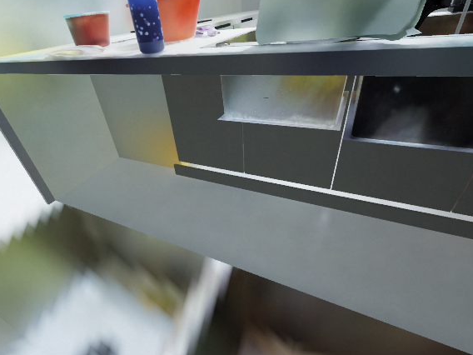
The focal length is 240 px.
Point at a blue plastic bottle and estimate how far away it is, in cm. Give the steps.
Position in the image: (148, 2)
Endpoints: (131, 17), (158, 11)
Span in pixels = sqrt((158 - 131)**2 + (17 - 11)**2) = 28 px
Actual span ~ 6.4 cm
Distance from the camera = focal length * actual span / span in pixels = 240 * 6.4 / 28 = 54.9 cm
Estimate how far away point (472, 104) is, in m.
0.434
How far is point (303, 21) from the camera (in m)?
0.451
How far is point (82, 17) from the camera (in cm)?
81.5
